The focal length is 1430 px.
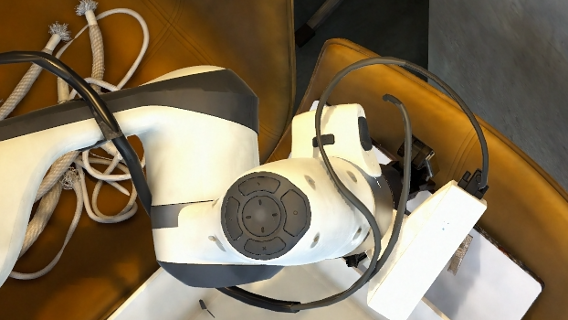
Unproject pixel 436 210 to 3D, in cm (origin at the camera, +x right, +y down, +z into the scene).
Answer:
(13.1, 4.3, 122.9)

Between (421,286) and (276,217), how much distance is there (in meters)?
0.199

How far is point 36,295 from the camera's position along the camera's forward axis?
1.612 m

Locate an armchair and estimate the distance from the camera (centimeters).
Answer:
(305, 32), 250.9 centimeters

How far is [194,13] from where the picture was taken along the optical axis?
1686 mm

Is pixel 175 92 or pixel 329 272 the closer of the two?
pixel 175 92

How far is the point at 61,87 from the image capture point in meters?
1.721

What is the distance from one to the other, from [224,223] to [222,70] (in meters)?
0.145

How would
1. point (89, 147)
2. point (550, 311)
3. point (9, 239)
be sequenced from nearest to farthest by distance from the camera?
point (9, 239), point (89, 147), point (550, 311)

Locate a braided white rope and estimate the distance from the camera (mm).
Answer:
(96,35), 1741 mm

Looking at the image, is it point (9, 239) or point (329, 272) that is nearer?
point (9, 239)

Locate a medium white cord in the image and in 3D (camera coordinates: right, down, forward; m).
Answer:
(75, 181), at (-0.242, 0.025, 1.667)

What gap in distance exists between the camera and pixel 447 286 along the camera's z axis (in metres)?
1.479

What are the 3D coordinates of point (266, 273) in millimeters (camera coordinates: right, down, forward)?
(-15, 94, 1182)

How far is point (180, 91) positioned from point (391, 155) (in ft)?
1.129

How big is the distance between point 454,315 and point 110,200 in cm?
43.0

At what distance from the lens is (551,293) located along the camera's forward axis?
1.399 meters

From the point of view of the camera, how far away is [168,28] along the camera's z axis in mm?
1723

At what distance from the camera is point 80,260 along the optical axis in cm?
162.5

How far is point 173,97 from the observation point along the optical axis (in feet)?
3.829
